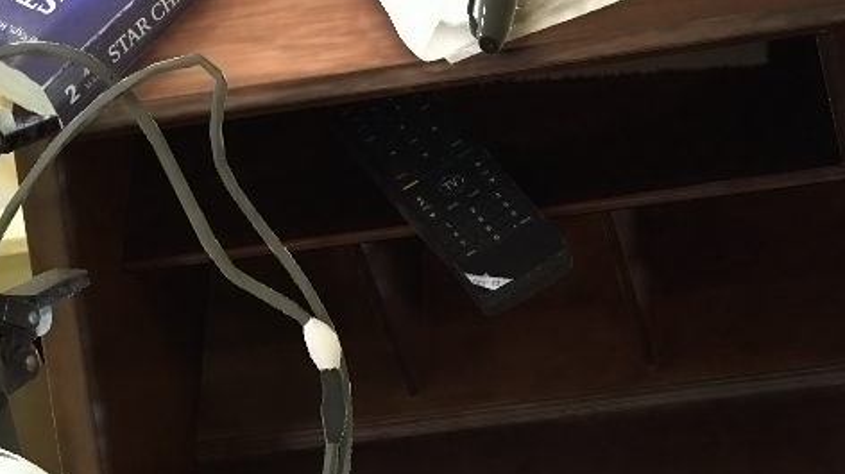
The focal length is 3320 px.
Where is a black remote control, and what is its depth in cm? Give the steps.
Position in the image: (452, 165)
Opposite edges: (408, 223), (490, 155)
Apparent span = sqrt((490 - 408)^2 + (223 - 155)^2) = 107 px
Physical span ≈ 5.1 cm
Distance from the camera = focal length * physical span / apparent span = 3320 * 5.1 / 107 = 158.2 cm
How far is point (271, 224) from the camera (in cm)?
163.4
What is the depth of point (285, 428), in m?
1.721
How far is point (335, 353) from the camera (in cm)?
126.4
